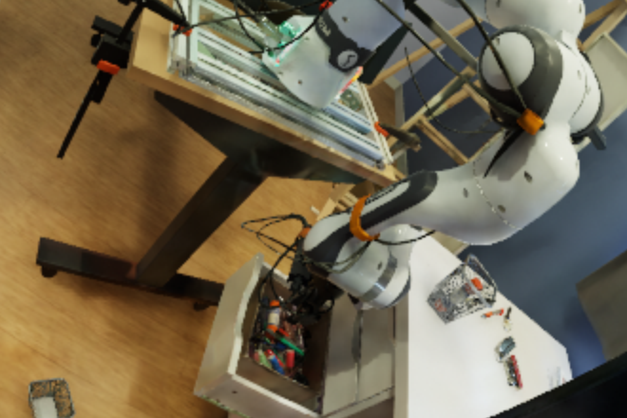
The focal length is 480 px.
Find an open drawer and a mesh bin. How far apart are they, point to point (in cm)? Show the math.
Open drawer: pixel (223, 365), depth ≈ 87.5 cm
Mesh bin: pixel (432, 299), depth ≈ 97.2 cm
Difference in the image plane ≈ 42.7 cm
Depth difference = 97.2 − 87.5 = 9.7 cm
Straight-line distance = √(difference in the image plane² + depth difference²) = √(42.7² + 9.7²) = 43.8 cm
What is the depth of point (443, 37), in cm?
129.4
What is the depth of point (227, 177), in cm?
95.9
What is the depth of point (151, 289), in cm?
122.5
